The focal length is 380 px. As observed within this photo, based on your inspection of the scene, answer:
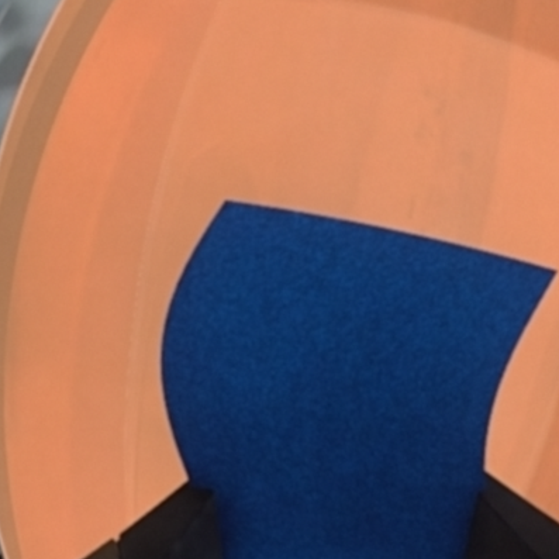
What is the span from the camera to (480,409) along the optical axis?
0.191 feet

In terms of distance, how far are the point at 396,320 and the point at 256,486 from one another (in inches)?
1.59

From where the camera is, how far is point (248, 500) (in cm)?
6.4

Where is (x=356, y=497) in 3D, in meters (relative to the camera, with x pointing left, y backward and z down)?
(-0.013, -0.061, 0.041)

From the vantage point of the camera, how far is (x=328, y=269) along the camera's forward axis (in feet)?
0.204

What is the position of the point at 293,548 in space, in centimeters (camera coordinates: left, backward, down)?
(-0.1, -6.3, 5.4)

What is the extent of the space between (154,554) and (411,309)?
0.188 ft

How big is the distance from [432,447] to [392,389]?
14 millimetres

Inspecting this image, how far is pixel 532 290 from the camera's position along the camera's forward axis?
5.7 centimetres

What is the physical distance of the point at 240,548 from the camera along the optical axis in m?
0.065

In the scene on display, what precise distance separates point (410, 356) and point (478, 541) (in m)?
0.041

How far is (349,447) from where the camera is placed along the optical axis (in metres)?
0.062

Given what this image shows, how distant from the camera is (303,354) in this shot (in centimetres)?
6.3

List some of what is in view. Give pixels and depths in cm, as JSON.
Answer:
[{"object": "dark blue sponge", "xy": [355, 518], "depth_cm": 6.1}]

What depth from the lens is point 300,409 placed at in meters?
0.063
